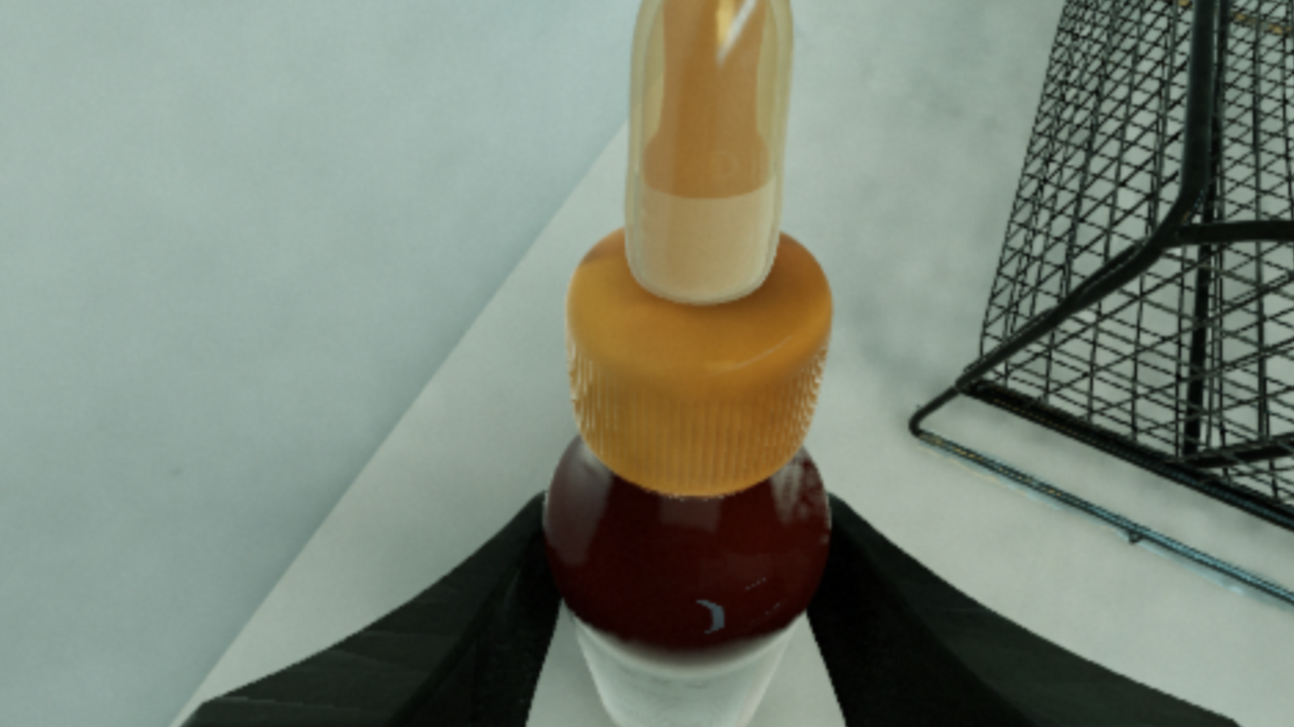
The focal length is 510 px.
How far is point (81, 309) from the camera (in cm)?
9.4
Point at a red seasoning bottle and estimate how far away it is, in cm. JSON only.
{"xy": [664, 643], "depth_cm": 7.1}
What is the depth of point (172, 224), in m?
0.102
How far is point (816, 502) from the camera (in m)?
0.083
